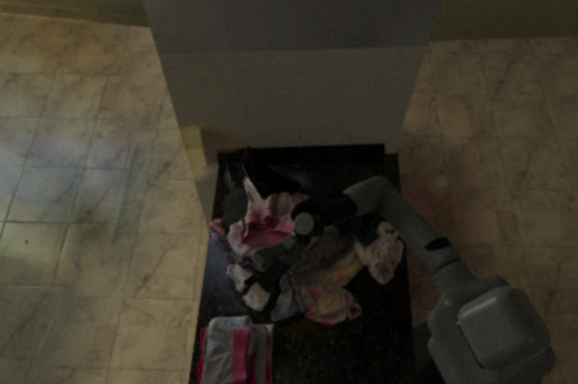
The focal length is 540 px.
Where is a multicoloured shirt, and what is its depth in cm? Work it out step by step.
Pixel: (330, 303)
Edge pixels: (303, 303), (350, 293)
Span in pixels = √((350 - 303)² + (303 - 293)²) = 48 px
Real span ≈ 16.0 cm
Depth = focal length · real span / span in pixels = 540 · 16.0 / 48 = 180.0 cm
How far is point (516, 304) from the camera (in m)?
1.148
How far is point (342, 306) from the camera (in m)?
1.748
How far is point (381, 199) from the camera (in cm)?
163.2
